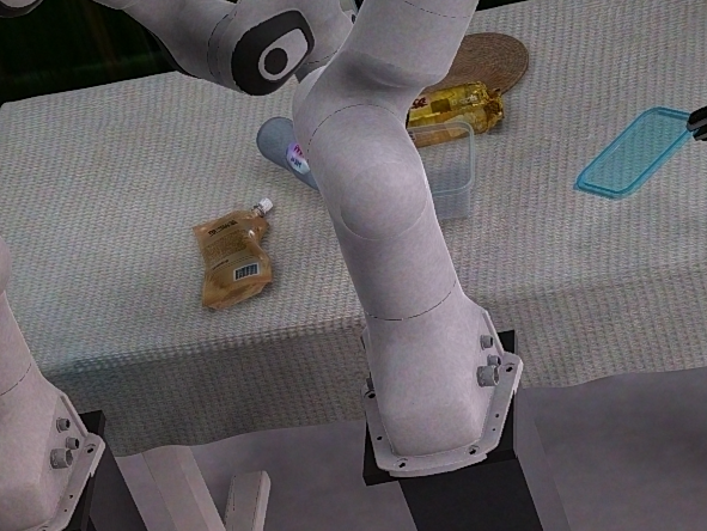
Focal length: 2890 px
Q: What depth would a depth sensor at the camera report for the translucent blue rounded rectangle @ <626, 171>? Measure in centimeters. No need to be exact.
A: 333
Q: Which of the two, the spot at <426, 397> or the spot at <206, 140>, is further from the camera?
A: spot at <206, 140>
Q: Pick the farther one: the spot at <348, 440> or the brown spouted pouch @ <224, 262>.
A: spot at <348, 440>
Q: From the camera, how far is the spot at <371, 250>? Measure in centimeters. No need to be exact.
A: 306
